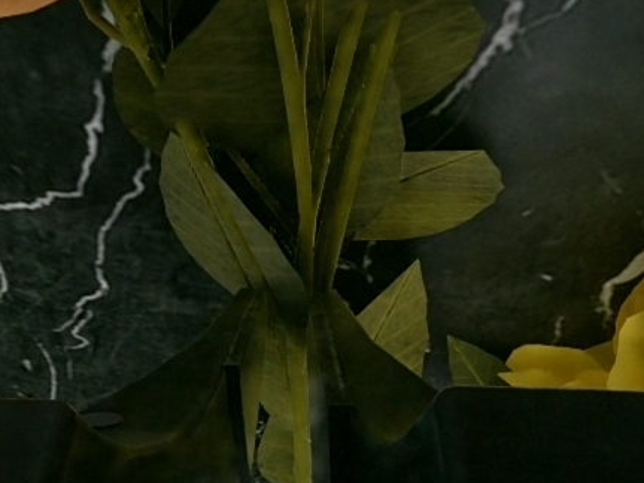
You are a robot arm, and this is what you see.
Query: Okay, the spot at x=544, y=29 versus the spot at x=474, y=26: which one's closer to the camera?
Result: the spot at x=474, y=26
Query: Is the spot at x=477, y=190 in excess of 22 cm from the lens? (yes/no)
Result: no
Query: Looking at this photo, what's the depth of the spot at x=215, y=362? Answer in cm.
Result: approximately 9.6 cm
Query: Not the pixel distance, the real one: how far is the spot at x=215, y=362 from the spot at x=544, y=29? Answer in cm.
Result: approximately 9.2 cm
Query: Find the distance between the spot at x=303, y=355 and the camera. Answer in cm.
Result: approximately 15.3 cm
Query: Along the viewing direction, how far away is the spot at x=137, y=261? Answer in cm.
Result: approximately 17.0 cm
Query: What is the distance between the camera and the spot at x=291, y=319? Answer in cm.
Result: approximately 14.3 cm
Query: How far apart are the spot at x=303, y=355 and the spot at x=474, y=26 in real space, point to point? Answer in cm.
Result: approximately 8.0 cm
